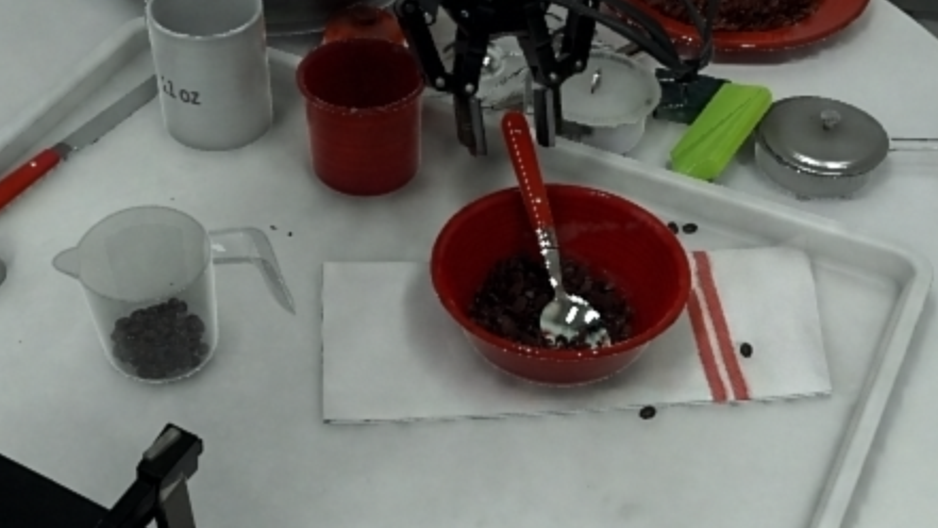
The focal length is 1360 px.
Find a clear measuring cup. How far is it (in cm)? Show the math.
Position in the image: (139, 250)
Edge pixels: (95, 325), (261, 230)
Apparent span = sqrt((261 - 95)^2 + (325 - 230)^2) = 191 px
Actual span ≈ 11.5 cm
Distance = focal length * actual span / apparent span = 1360 * 11.5 / 191 = 81.9 cm
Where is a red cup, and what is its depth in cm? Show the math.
Position in the image: (383, 126)
Edge pixels: (352, 38), (380, 195)
Apparent span = sqrt((380 - 352)^2 + (195 - 38)^2) = 159 px
Actual span ≈ 11.4 cm
Distance = focal length * actual span / apparent span = 1360 * 11.4 / 159 = 97.5 cm
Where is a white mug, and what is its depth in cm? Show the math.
Position in the image: (213, 103)
Edge pixels: (155, 68), (267, 58)
Apparent span = sqrt((267 - 155)^2 + (68 - 58)^2) = 112 px
Actual span ≈ 7.9 cm
Distance = focal length * actual span / apparent span = 1360 * 7.9 / 112 = 95.9 cm
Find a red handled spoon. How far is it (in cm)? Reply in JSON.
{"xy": [566, 314], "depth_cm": 88.7}
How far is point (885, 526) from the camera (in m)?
0.816
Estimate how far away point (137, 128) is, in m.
1.024
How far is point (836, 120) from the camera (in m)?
1.007
